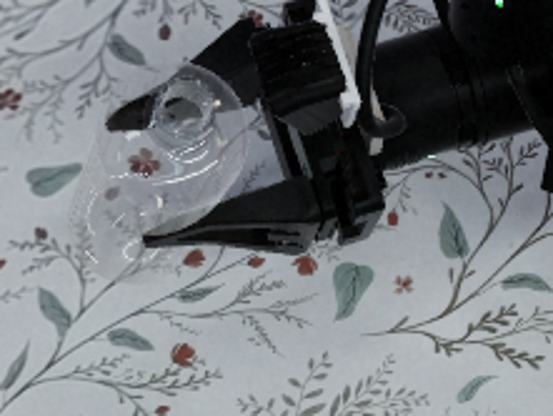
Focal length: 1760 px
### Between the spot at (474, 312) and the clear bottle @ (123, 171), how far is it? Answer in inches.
~9.0in

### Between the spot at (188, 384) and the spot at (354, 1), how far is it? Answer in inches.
~9.7in

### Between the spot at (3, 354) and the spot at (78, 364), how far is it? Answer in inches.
~1.4in

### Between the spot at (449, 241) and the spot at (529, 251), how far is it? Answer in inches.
~1.6in

